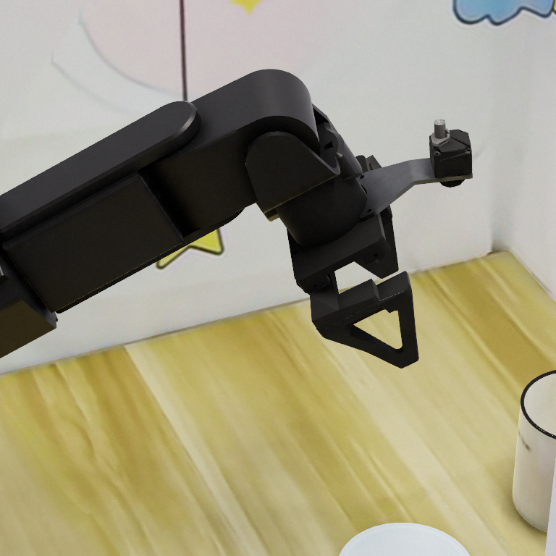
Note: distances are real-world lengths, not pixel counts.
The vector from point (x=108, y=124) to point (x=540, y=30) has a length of 0.4 m.
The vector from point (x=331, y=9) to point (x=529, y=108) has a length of 0.2 m.
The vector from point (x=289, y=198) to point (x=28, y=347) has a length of 0.4 m.
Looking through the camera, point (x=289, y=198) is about 1.4 m away.
